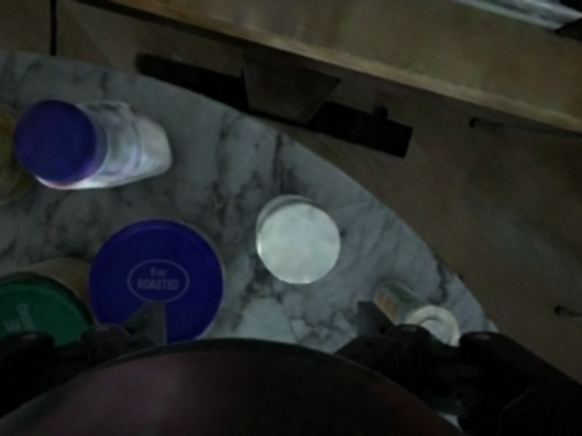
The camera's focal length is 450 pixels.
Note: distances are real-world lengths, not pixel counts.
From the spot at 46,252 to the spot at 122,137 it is 17 cm.
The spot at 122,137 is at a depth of 24 cm.
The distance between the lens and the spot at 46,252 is 35 cm.
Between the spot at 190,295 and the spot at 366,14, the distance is 27 cm.
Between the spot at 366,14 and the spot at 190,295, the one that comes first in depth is the spot at 190,295.
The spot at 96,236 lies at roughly 35 cm from the camera.
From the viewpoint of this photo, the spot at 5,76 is 33 cm away.
